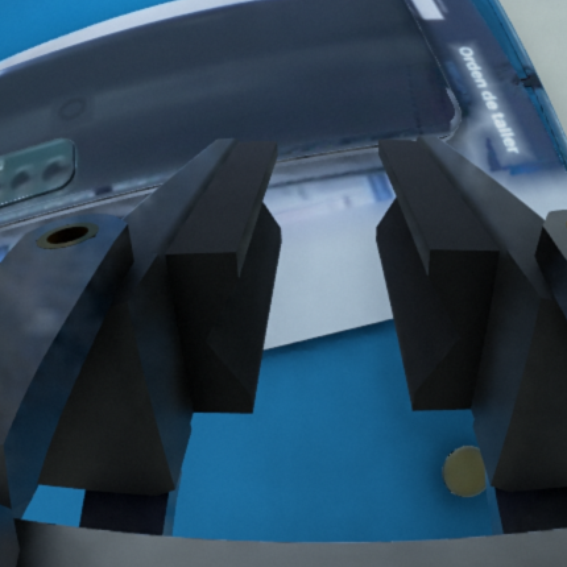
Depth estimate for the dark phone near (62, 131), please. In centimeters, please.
16.5 cm
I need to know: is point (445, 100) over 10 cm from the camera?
yes
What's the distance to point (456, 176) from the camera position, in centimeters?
7.3 cm
